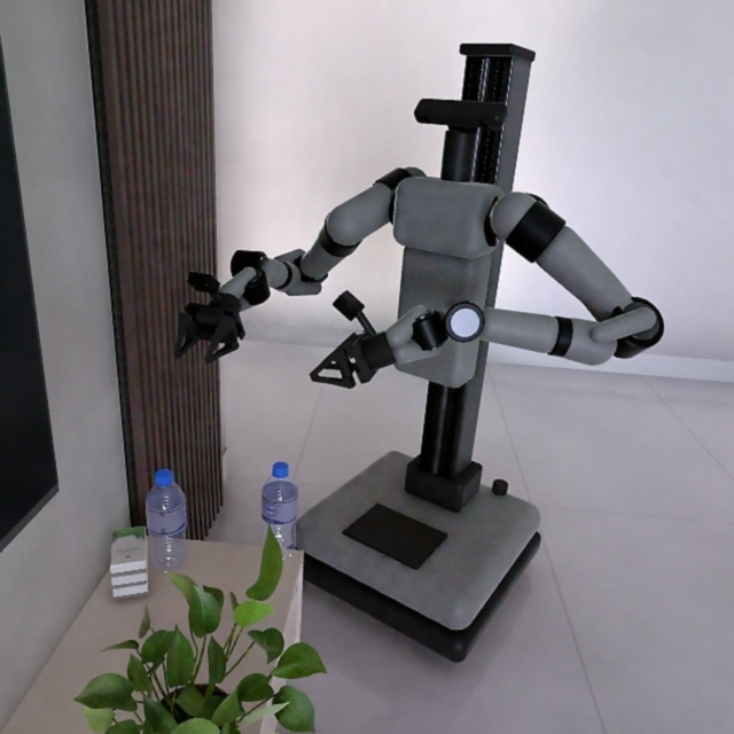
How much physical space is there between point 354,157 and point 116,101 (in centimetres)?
189.6

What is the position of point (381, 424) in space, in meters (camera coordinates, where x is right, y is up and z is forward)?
(0.054, -0.219, 2.361)

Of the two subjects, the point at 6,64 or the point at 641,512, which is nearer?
the point at 6,64

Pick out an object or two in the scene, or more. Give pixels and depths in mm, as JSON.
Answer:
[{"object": "clear water bottle", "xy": [161, 536], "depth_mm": 1099}, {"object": "green potted plant", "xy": [302, 662], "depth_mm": 716}, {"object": "small white box", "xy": [125, 549], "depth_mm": 1076}]

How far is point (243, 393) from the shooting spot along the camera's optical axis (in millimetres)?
2530

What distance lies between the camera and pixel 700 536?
1840 millimetres

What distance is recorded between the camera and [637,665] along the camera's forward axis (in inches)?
54.16

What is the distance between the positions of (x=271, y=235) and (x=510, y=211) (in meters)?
2.036

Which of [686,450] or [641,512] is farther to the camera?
[686,450]

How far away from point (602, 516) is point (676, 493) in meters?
0.337

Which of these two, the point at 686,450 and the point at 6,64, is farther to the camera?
the point at 686,450

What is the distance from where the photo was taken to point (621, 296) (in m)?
1.000

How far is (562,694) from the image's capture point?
4.241 ft

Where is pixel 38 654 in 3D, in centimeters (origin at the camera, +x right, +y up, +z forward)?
(-48.3, -42.2, 91.6)

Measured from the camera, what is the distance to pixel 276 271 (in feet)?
4.271

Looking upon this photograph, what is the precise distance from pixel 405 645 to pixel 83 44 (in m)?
1.285

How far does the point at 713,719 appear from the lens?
4.138 ft

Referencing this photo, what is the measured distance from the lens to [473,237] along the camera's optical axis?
1.152 metres
